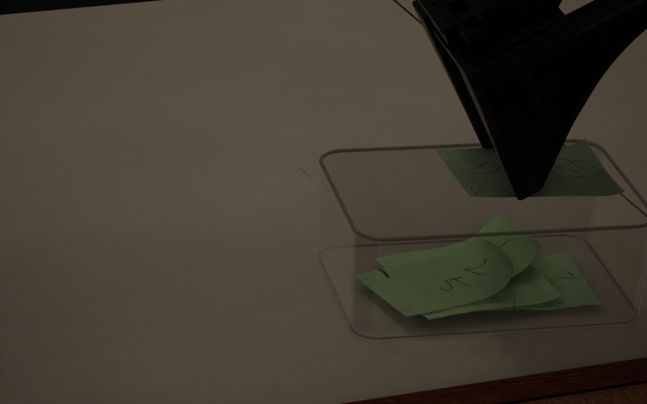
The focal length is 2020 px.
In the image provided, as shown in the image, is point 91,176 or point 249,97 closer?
point 91,176

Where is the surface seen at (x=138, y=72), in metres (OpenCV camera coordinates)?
(-0.115, -0.080, 1.253)

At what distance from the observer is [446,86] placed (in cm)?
125.9

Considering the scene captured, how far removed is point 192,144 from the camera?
116.2 cm

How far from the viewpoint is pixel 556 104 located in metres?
0.90

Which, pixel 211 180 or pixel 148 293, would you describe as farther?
pixel 211 180

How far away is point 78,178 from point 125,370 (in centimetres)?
20.6

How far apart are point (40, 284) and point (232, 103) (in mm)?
251

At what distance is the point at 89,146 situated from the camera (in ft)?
3.78

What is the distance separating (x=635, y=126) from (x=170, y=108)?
279 mm

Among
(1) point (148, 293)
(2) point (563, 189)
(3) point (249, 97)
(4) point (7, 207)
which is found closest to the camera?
(2) point (563, 189)

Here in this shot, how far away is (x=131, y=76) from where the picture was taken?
1.25 m

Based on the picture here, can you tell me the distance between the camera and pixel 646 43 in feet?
4.40

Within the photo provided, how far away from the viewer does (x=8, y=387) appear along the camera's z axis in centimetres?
91.6

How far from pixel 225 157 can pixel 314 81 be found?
0.13m

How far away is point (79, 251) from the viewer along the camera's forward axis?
3.404 feet

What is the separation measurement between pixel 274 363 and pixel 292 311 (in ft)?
0.17

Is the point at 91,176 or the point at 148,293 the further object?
the point at 91,176

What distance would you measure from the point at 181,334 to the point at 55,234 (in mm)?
121

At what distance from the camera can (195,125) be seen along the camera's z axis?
1.19 metres

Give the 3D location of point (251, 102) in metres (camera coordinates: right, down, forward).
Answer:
(-0.044, -0.060, 1.221)

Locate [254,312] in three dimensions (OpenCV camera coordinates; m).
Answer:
(-0.034, 0.054, 0.990)

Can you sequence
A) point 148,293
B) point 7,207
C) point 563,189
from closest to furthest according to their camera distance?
point 563,189 < point 148,293 < point 7,207
